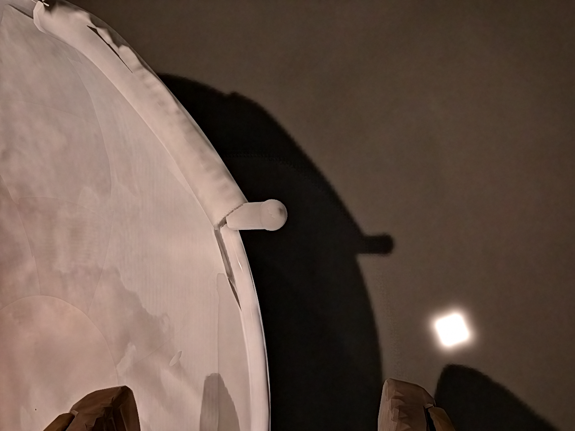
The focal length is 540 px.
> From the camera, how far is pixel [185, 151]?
158 mm
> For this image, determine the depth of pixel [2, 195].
259 mm
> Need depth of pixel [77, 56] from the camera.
188 mm
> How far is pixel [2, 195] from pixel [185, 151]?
148 mm
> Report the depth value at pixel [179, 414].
210 mm
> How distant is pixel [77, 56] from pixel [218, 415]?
135 mm
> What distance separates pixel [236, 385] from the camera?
173 mm
